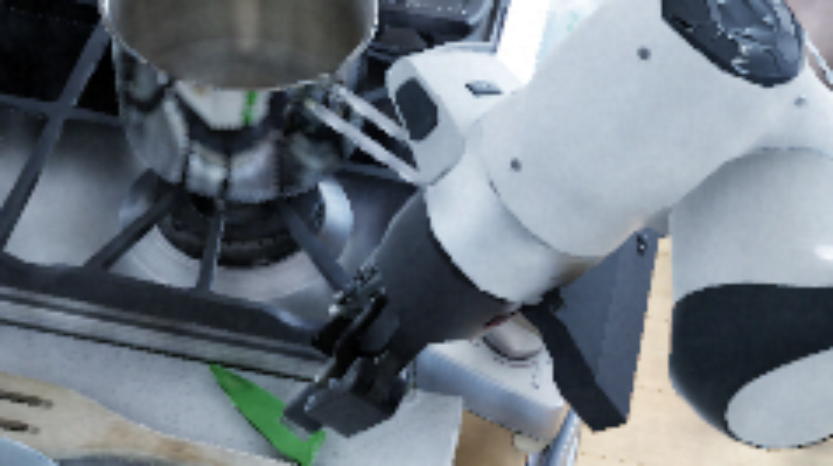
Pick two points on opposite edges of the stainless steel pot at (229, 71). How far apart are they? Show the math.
Physical span ≈ 15.8 cm
Edge pixels: (119, 92), (366, 44)
Apparent span = √((366 - 119)² + (92 - 44)²) = 252 px
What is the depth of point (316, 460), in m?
0.98
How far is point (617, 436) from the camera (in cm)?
219.0
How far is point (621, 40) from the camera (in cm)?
65.3
